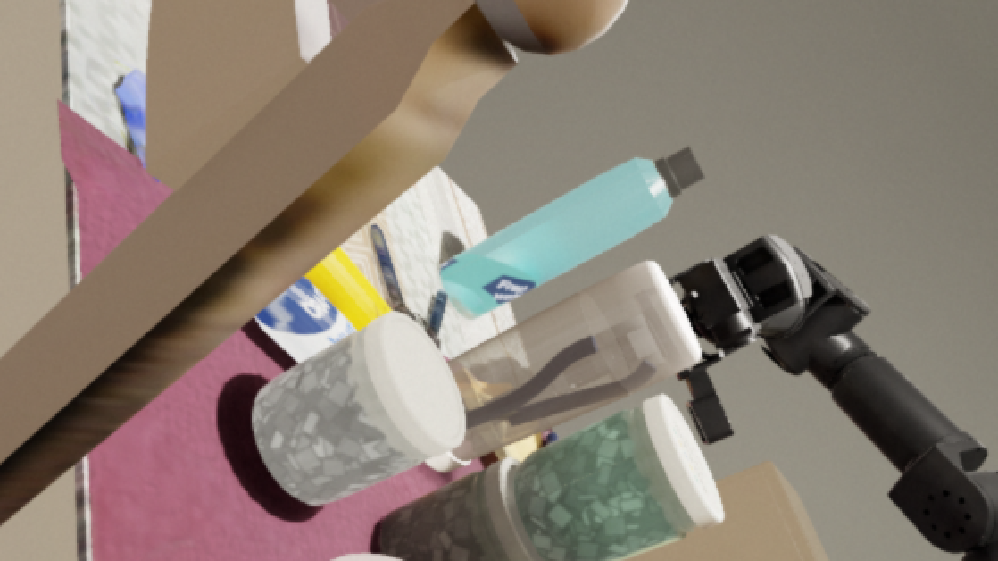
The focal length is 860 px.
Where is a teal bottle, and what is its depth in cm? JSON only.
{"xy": [547, 254], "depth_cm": 102.5}
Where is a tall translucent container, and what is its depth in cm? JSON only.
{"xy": [534, 395], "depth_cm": 74.1}
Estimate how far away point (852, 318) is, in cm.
111.1
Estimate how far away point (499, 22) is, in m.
0.221
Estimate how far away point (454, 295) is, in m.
1.068
